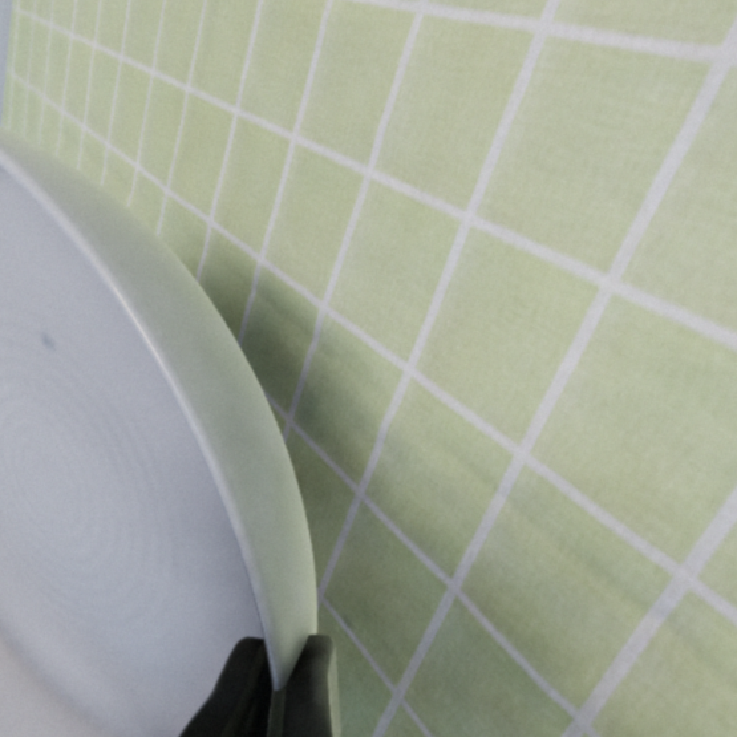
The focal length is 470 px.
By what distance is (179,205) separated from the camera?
0.211 metres

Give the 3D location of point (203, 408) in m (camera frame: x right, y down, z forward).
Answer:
(-0.021, 0.003, 0.067)

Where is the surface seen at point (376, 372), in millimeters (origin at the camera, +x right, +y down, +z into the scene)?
(4, -4, 148)

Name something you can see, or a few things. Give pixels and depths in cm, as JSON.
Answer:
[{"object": "grey blue plate", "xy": [21, 559], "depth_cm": 15.9}]

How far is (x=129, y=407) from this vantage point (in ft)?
0.353

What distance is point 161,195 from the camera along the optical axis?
221 mm

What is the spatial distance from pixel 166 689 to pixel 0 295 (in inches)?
4.17

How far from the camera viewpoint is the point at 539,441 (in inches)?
4.55

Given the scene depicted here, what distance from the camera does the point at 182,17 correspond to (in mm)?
189

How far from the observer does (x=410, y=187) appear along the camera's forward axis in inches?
4.96

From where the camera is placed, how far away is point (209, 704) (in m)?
0.077

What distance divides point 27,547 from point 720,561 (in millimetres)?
175

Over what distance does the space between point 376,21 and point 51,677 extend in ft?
0.738

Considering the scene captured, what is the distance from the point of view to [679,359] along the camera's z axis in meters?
0.091
